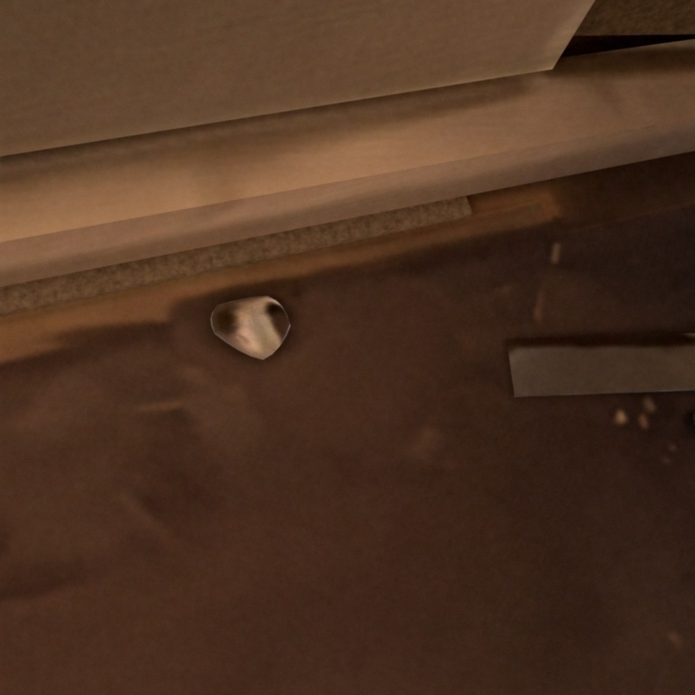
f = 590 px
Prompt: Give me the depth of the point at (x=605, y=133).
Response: Approx. 21.4 cm.

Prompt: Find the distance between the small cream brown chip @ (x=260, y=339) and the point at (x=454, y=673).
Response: Approx. 15.3 cm.

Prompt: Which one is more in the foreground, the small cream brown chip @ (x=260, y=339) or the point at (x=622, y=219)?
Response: The small cream brown chip @ (x=260, y=339).

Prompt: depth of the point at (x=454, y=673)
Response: Approx. 23.3 cm.

